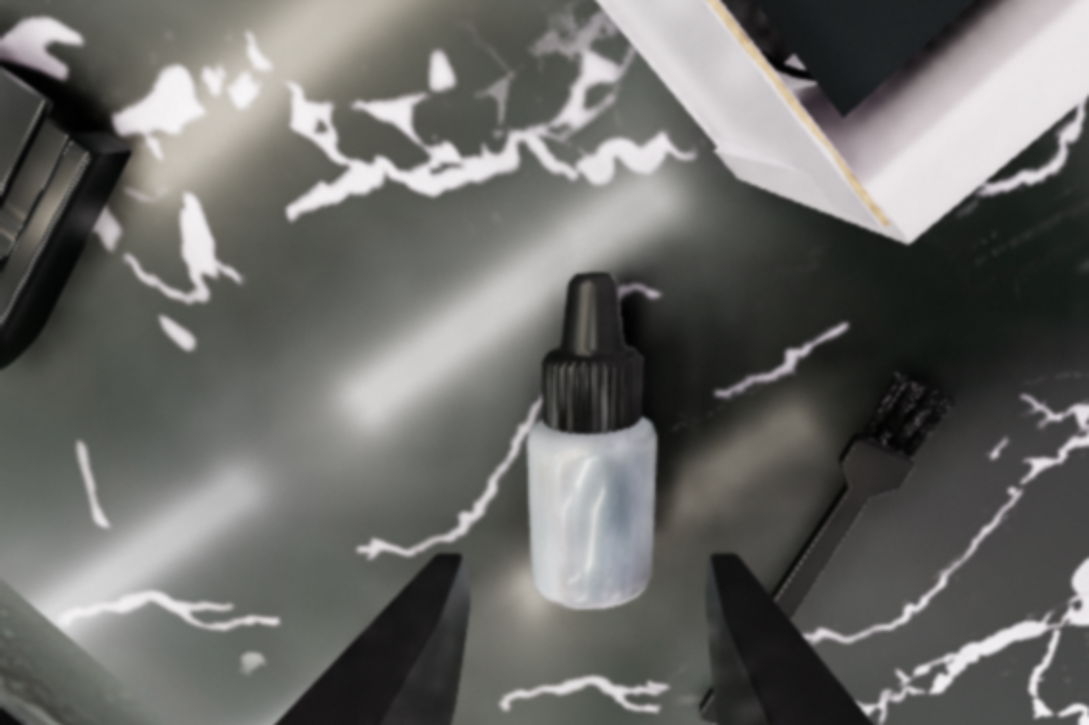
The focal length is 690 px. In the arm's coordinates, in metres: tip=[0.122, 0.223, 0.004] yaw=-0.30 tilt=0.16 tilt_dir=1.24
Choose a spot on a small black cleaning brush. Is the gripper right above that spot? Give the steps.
Small black cleaning brush: pixel (868, 459)
Spot straight below the gripper: (588, 557)
Error right in the picture ≈ 0.048 m
Error up in the picture ≈ 0.010 m
Picture right, in the arm's axes = (cos(yaw), sin(yaw)) = (cos(-0.30), sin(-0.30)) = (0.955, -0.296)
Picture up, in the arm's axes = (-sin(yaw), cos(yaw)) = (0.296, 0.955)
Move = error right · picture right + error up · picture up = 0.048 · (0.955, -0.296) + 0.010 · (0.296, 0.955) = (0.049, -0.005) m
Goal = tip + move = (0.122, 0.223) + (0.049, -0.005) = (0.171, 0.218) m
Distance to move = √(0.049² + (-0.005)²) = 0.049 m
Lined up (within 0.02 m)? 0.049 ≥ 0.02, so no
